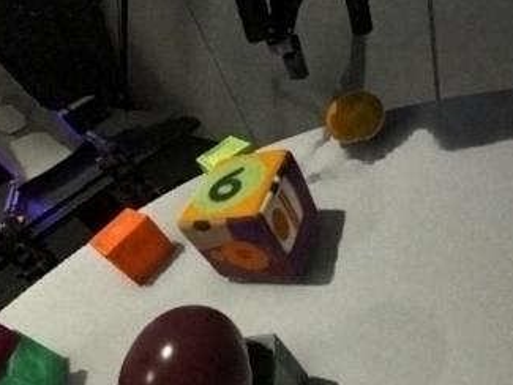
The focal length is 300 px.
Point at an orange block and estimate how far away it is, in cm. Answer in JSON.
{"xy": [120, 240], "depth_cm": 28.4}
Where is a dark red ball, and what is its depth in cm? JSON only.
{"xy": [202, 384], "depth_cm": 9.8}
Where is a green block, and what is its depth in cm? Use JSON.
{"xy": [41, 384], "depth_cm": 23.4}
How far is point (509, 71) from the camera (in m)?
0.749
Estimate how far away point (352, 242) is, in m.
0.235
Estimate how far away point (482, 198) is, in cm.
21.6
